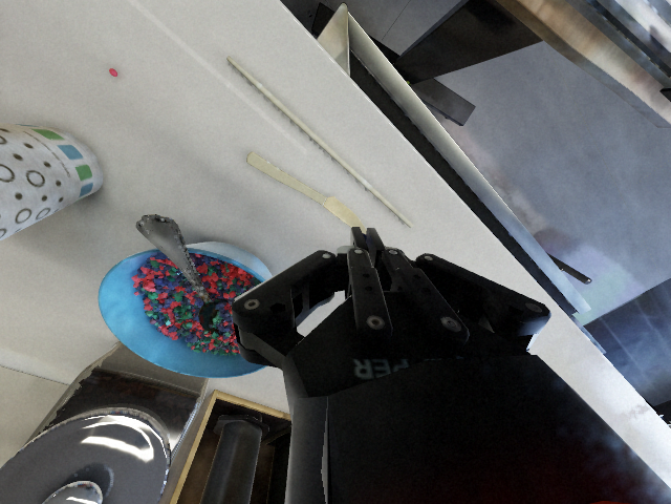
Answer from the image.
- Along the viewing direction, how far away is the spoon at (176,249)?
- It's 17.4 cm away.
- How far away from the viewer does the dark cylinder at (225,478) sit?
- About 32.0 cm.
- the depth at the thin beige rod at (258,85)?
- Around 18.1 cm.
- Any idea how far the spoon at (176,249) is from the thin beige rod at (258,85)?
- Looks like 14.3 cm.
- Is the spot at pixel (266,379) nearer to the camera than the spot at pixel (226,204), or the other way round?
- The spot at pixel (226,204) is closer.
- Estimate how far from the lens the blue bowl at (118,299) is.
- Its depth is about 22.1 cm.
